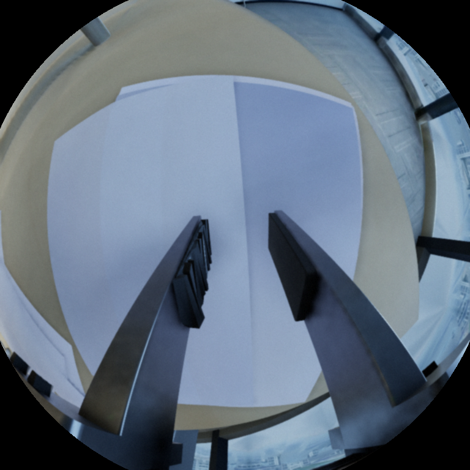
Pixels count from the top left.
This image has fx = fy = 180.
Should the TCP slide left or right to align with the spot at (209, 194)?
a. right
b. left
b
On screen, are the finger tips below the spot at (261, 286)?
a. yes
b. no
b
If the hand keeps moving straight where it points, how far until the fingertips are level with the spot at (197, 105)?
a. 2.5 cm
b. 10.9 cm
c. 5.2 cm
c
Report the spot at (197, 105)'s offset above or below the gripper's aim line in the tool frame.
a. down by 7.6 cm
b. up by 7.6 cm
b
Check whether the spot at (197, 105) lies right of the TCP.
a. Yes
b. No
b
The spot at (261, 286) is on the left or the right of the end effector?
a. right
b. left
a
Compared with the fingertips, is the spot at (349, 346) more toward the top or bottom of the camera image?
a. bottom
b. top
a
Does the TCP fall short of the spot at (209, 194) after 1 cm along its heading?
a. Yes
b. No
a
